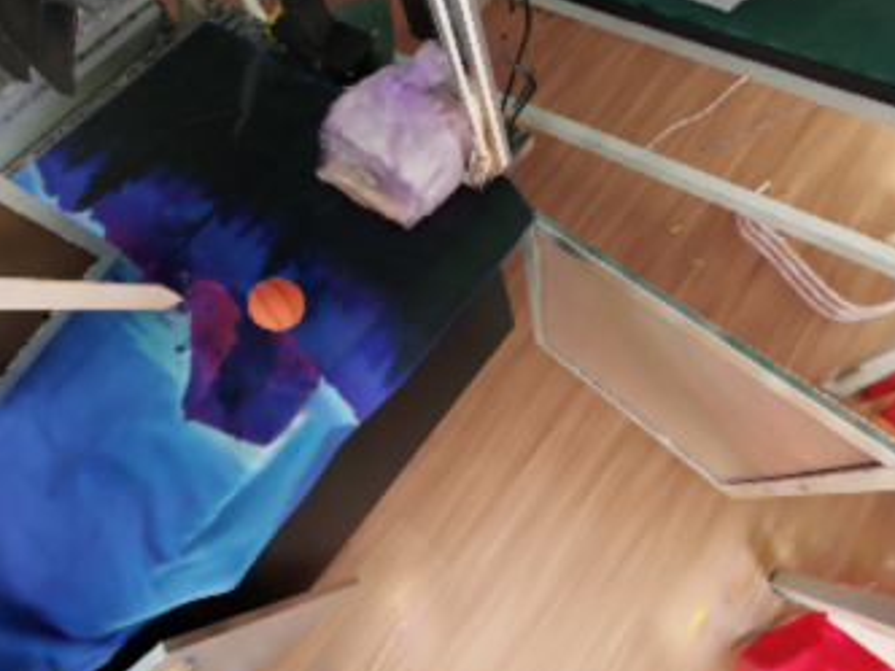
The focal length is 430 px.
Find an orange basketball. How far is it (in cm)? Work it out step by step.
Location: (273, 295)
Opposite edges: (256, 284), (294, 323)
Span in the image = sqrt((294 - 256)^2 + (323 - 284)^2) = 54 px
Real span: about 5.9 cm
Depth = focal length * real span / span in the image = 430 * 5.9 / 54 = 47.0 cm
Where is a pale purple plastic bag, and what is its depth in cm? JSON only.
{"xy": [389, 160], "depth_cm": 55.7}
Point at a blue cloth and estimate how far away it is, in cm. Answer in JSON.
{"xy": [233, 416], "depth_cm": 49.6}
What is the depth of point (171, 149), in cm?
70.9
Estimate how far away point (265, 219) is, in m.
0.61
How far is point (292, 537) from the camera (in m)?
0.79
